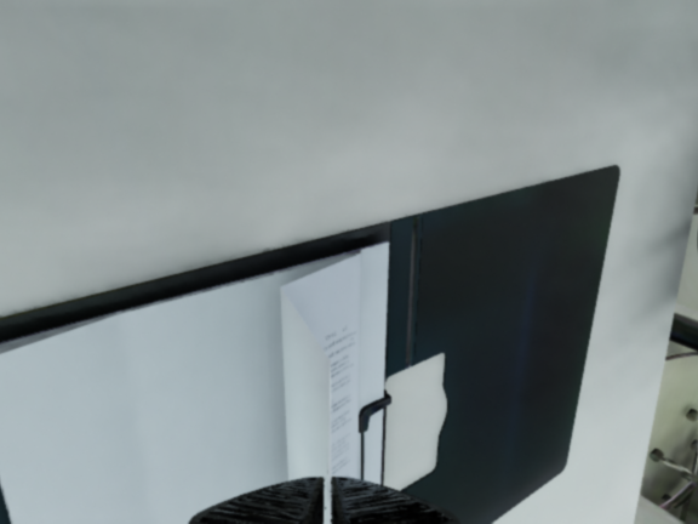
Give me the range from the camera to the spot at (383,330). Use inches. It's 13.8 inches away.
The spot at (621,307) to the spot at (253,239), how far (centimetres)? The distance is about 43.5 centimetres.
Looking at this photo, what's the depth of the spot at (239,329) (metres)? The camera is 0.284 metres from the spot at (239,329).
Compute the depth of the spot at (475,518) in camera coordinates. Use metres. Around 0.520 metres.
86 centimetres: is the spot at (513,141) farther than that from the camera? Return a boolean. False
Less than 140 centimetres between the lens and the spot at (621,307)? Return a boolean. True
